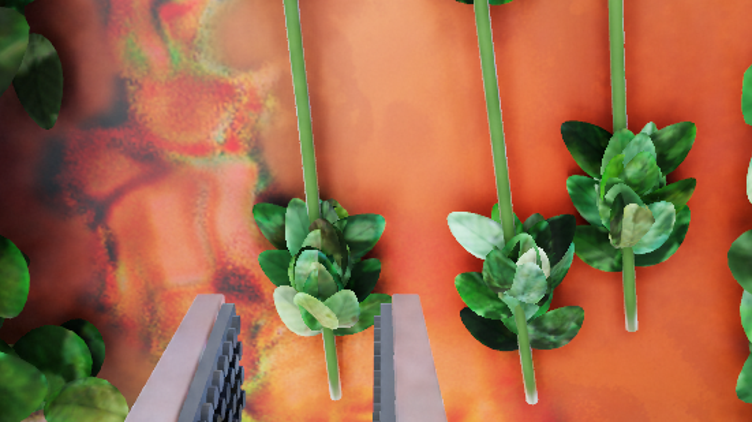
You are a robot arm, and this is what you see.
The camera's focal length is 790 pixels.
- the spot at (579, 53) sideways correction: 4 in to the right
- the leafy green stem at pixel (307, 279) ahead of fingertips along the tool axis: 7 in
- Aim at the spot at (579, 53) image vertical direction: up
- required lateral move for the leafy green stem at pixel (307, 279): left
- jaw tips to the spot at (579, 53) forward along the gripper's axis: 8 in
